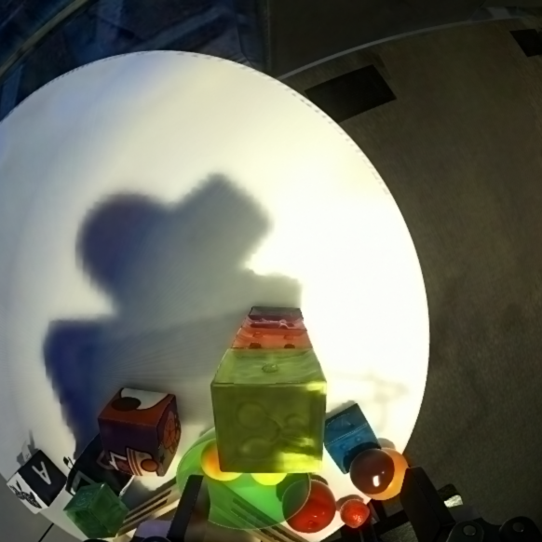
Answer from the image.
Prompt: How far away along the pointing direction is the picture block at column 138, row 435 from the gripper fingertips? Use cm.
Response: About 14.3 cm.

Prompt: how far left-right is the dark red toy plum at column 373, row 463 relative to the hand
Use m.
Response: That's 0.089 m right.

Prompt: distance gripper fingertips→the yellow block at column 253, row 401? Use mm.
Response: Estimated at 41 mm.

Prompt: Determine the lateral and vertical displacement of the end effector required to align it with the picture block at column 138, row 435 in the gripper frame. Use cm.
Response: Shift 16.2 cm left and 9.0 cm down.

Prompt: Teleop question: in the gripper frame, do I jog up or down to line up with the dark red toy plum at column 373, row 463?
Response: The gripper should go down.

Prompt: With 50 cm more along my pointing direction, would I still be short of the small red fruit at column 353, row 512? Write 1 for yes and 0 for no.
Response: 0

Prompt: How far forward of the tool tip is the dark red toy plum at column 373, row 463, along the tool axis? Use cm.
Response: That'd be 14.3 cm.

